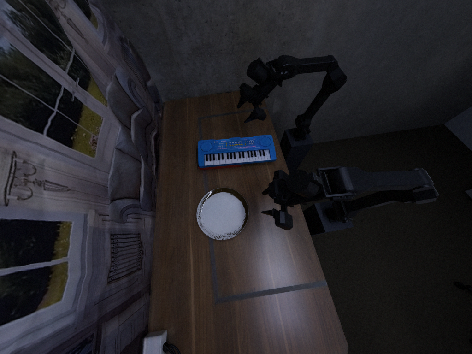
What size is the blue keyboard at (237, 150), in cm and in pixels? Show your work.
Actual span: about 42.6 cm
Opposite edges: (197, 154), (274, 147)
Span in pixels = sqrt((274 - 197)^2 + (154 - 147)^2) = 77 px
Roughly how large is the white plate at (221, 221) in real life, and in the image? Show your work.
Actual span: about 26.2 cm
Opposite edges: (203, 232), (241, 194)
Span in pixels = sqrt((241 - 203)^2 + (232 - 194)^2) = 54 px
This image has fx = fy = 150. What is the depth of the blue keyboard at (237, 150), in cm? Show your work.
Depth = focal length * actual span / span in pixels = 150 * 42.6 / 77 = 83.0 cm
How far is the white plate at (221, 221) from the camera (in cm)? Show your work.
Depth = focal length * actual span / span in pixels = 150 * 26.2 / 54 = 72.8 cm
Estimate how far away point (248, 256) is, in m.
0.700
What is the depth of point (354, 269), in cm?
139.1
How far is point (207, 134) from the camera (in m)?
1.015
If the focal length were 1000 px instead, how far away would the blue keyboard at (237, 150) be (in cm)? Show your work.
Depth = focal length * actual span / span in pixels = 1000 * 42.6 / 77 = 553.2 cm
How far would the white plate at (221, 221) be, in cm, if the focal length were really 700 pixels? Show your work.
Depth = focal length * actual span / span in pixels = 700 * 26.2 / 54 = 339.6 cm
